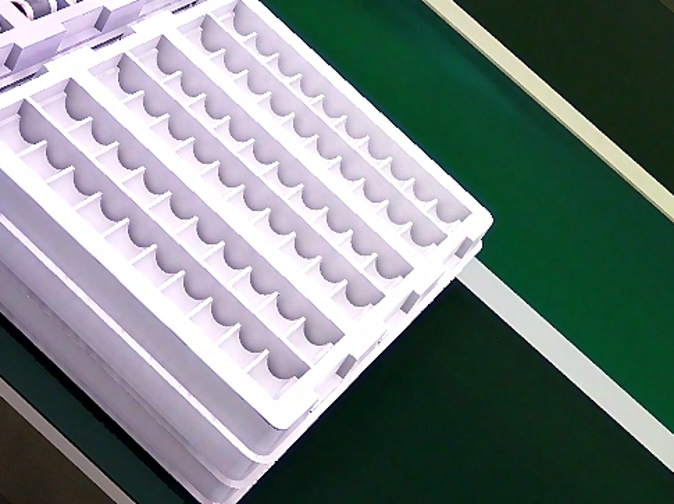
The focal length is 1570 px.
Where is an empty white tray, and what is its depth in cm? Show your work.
Location: (252, 231)
Endpoints: (72, 52), (383, 349)
Span in the image = √((383 - 72)² + (349 - 52)²) = 430 px
Physical span ≈ 26.7 cm
Distance = focal length × physical span / span in the image = 1570 × 26.7 / 430 = 97.5 cm
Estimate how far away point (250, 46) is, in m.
1.147
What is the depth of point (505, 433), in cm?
109.2
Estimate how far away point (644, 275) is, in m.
1.375
